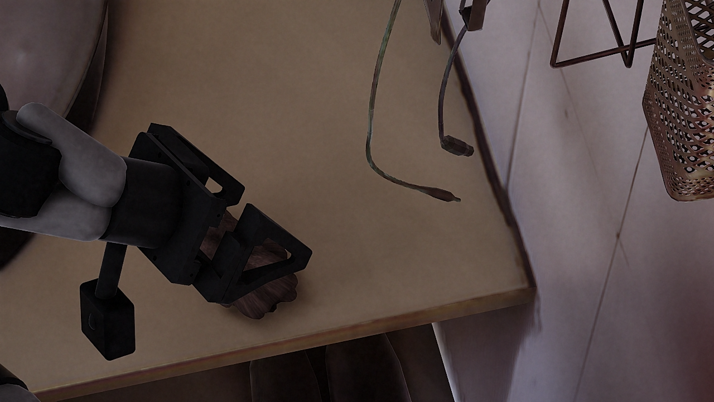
Input: How much more remote from the camera is the spot at <131, 219> than the brown mesh basket at <700, 86>?
A) 36 centimetres B) 67 centimetres
Output: A
Input: ok so the round greyish-brown cookware at <91, 77> and the spot at <348, 343>, which one is further away from the camera in this shot
A) the spot at <348, 343> B) the round greyish-brown cookware at <91, 77>
Output: A
Input: the spot at <586, 60> or the spot at <84, 150> nearer to camera
A) the spot at <84, 150> B) the spot at <586, 60>
Output: B
Input: What distance separates the dark power cord at <456, 149> from the brown mesh basket at <700, 86>?
A) 57 centimetres B) 114 centimetres
Output: A
Input: Between the wire wall rack at <609, 14> and the round greyish-brown cookware at <91, 77>, how far is it?
A) 139 centimetres B) 82 centimetres C) 236 centimetres
Output: B
Input: For this image, determine the depth of the wire wall rack at <609, 14>.
A) 826 centimetres B) 130 centimetres C) 240 centimetres D) 446 centimetres
Output: B
Input: What's the distance to the peeler at <432, 8> from the camera position?
A) 79 centimetres B) 46 centimetres C) 136 centimetres D) 27 centimetres
Output: C
